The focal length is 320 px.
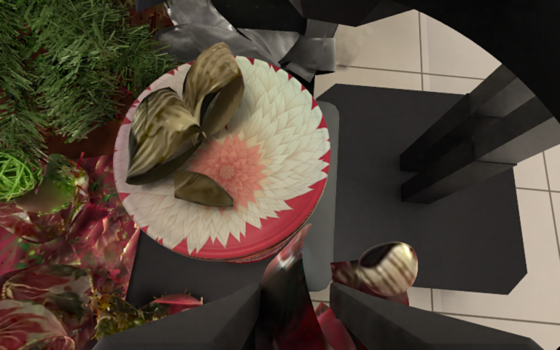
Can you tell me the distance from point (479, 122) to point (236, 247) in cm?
62.4

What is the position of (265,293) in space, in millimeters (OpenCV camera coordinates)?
(-5, 42, 113)

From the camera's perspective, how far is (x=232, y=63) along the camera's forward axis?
21.1 centimetres

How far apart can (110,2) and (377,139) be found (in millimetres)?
819

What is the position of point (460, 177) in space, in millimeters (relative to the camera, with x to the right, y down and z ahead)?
(385, 5, 688)

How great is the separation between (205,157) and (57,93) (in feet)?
0.52

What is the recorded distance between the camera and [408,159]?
0.90 meters

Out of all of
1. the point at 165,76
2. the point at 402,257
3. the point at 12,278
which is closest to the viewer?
the point at 402,257

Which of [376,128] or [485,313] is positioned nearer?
[376,128]

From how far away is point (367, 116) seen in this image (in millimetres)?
1009

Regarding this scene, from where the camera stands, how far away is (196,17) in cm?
43.4

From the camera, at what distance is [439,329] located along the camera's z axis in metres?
0.06

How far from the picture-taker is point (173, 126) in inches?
8.03

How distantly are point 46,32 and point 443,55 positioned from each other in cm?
149.6

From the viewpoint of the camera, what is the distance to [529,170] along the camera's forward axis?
123.6cm

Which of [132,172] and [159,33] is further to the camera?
[159,33]

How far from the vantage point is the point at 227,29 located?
42.3 cm

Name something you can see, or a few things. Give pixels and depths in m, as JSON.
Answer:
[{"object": "gold striped ribbon bow", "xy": [213, 73], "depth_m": 0.211}]
